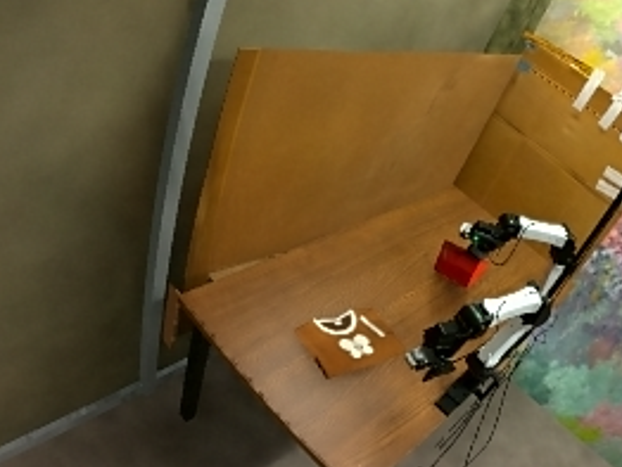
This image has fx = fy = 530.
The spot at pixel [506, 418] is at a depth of 2.54 meters.
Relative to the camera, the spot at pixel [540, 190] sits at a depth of 2.33 meters.
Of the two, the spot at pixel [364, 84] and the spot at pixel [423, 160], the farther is the spot at pixel [423, 160].
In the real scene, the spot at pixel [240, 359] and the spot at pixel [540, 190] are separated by 1.63 meters, point to point.
